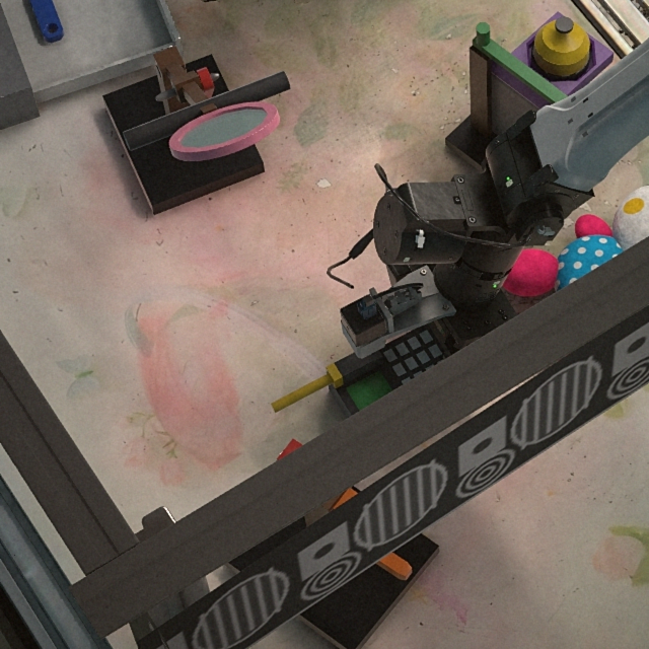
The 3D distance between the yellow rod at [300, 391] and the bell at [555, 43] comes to 37 cm.
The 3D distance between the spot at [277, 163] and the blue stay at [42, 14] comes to 28 cm.
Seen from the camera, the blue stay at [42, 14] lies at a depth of 247 cm.
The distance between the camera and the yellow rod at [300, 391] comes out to 225 cm.
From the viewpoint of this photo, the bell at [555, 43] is 226 cm away.
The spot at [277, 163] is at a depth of 240 cm.
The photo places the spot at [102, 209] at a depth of 239 cm.
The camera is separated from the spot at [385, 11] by 247 cm.
